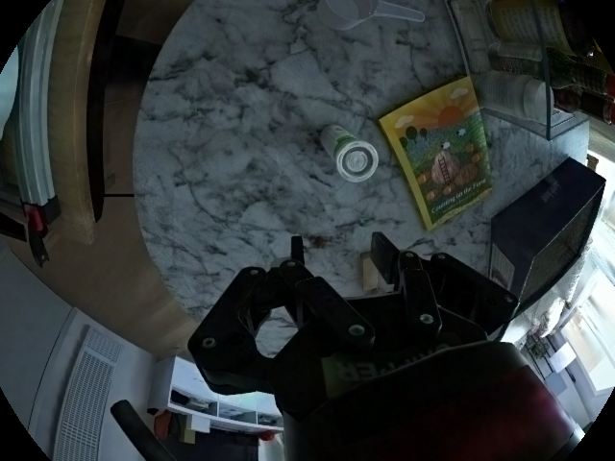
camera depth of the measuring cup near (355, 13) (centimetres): 16.4
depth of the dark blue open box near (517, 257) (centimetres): 29.4
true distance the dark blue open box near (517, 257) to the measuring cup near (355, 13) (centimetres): 42.9
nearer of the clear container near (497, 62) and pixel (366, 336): pixel (366, 336)
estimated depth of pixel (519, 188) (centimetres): 31.6
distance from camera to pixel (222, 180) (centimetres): 25.5
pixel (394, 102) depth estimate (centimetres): 22.5
